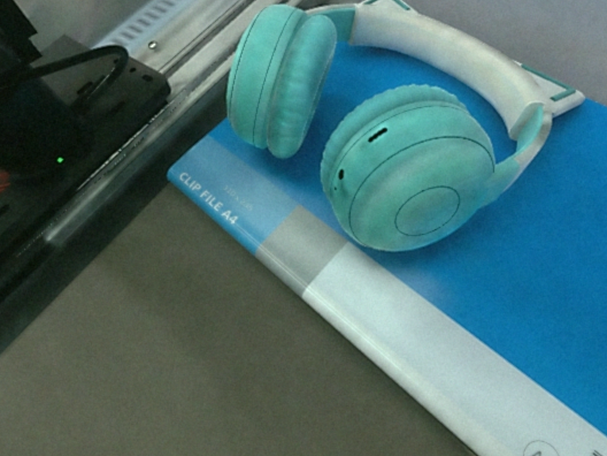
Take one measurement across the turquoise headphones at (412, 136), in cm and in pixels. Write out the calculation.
Real span ≈ 15.3 cm
Edges: (238, 45), (508, 187)
Span in the image = √((508 − 238)² + (187 − 45)²) = 305 px
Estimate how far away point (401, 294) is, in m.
0.209
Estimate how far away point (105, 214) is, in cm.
27.8
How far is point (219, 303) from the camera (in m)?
0.232
